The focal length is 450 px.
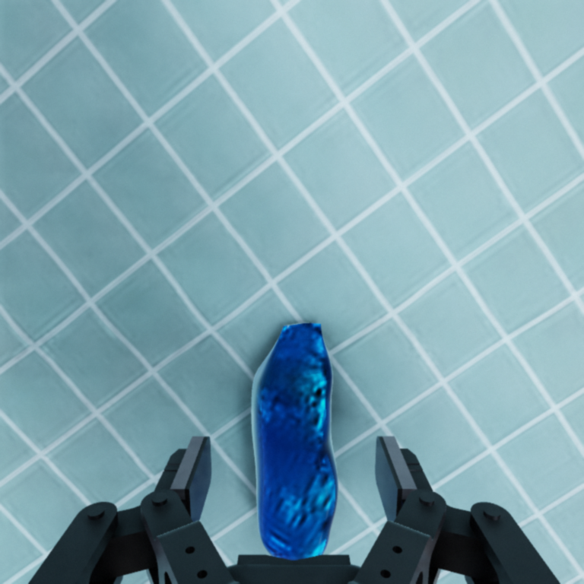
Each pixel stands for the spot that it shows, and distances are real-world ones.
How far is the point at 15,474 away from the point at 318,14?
27.6cm

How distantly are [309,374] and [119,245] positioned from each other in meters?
0.110

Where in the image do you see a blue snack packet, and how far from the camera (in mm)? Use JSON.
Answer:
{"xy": [296, 385], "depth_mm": 197}

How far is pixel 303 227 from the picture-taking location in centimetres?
21.6

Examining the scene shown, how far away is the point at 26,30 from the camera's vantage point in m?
0.199

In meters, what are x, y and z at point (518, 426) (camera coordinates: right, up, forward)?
(0.119, -0.071, 0.236)

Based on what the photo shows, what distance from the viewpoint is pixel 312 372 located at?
0.200m

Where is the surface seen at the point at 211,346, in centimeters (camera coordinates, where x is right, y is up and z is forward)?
(-4.0, -2.7, 22.6)

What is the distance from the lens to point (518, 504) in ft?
0.802

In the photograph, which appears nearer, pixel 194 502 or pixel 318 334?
pixel 194 502

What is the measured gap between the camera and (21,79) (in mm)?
203

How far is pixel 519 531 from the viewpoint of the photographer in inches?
5.17

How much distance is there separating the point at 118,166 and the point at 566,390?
0.818ft

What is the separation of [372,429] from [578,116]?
0.180 meters

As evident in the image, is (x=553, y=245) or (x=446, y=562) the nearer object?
(x=446, y=562)

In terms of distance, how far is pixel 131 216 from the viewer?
0.215 m

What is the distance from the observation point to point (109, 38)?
0.199m

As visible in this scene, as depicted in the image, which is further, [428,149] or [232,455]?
[232,455]
